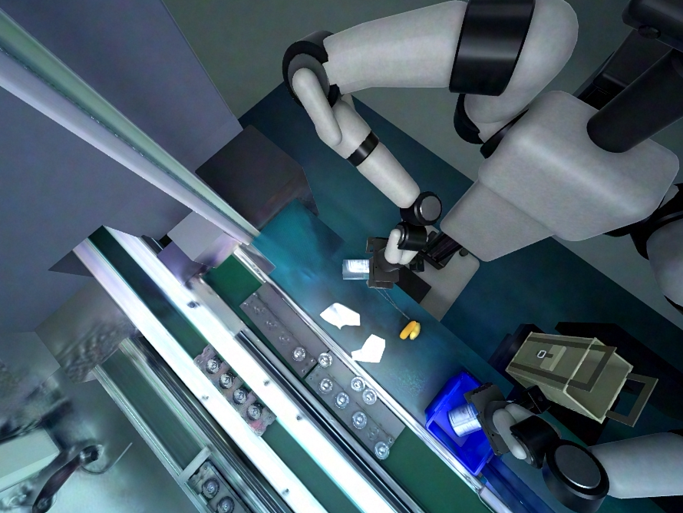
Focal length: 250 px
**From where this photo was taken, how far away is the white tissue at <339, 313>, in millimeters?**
Approximately 723mm

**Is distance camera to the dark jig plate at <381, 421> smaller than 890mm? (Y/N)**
Y

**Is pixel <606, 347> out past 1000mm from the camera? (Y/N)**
N

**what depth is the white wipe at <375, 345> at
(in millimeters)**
Approximately 699mm

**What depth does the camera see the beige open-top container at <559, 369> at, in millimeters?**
Approximately 700mm

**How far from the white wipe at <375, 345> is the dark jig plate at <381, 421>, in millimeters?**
Approximately 184mm

